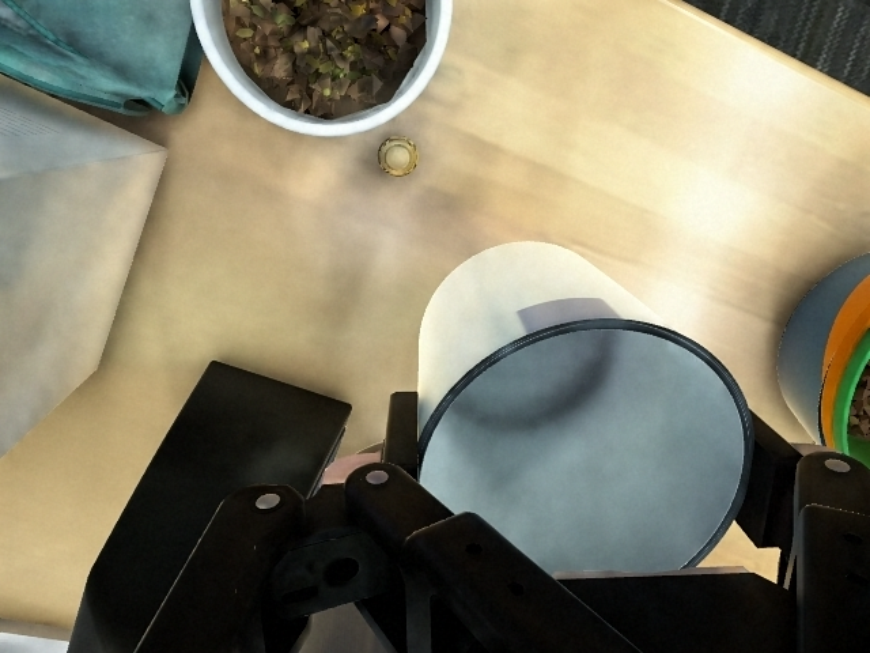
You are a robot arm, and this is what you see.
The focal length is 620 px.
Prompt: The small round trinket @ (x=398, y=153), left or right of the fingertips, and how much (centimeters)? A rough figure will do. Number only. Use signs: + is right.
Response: -4

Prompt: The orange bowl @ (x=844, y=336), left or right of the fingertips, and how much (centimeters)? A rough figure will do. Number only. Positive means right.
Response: 14

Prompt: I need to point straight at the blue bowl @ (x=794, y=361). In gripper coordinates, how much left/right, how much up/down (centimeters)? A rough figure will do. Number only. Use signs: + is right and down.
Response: [14, 3]

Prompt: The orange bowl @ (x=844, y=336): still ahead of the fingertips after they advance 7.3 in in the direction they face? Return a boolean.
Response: false

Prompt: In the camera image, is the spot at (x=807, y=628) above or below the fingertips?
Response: below

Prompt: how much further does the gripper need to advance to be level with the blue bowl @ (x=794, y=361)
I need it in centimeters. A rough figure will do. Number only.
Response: 11

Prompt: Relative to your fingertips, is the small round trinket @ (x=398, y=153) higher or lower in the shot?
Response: higher

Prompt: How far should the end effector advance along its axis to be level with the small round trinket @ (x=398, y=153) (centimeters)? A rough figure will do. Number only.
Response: 10

